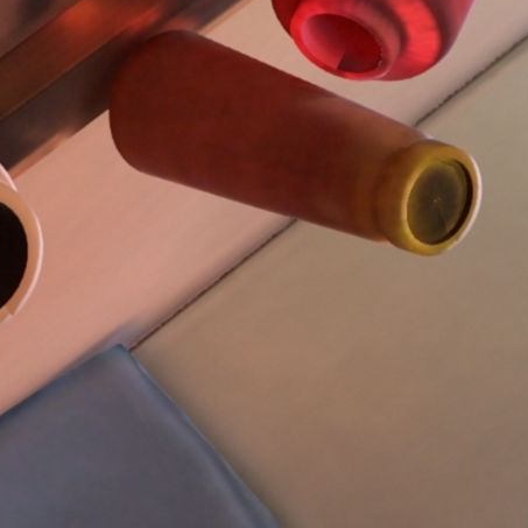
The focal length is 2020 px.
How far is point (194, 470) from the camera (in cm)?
72.4
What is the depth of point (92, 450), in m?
0.718
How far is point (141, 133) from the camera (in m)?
0.509
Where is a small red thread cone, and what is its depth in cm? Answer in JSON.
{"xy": [204, 133], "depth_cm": 48.9}
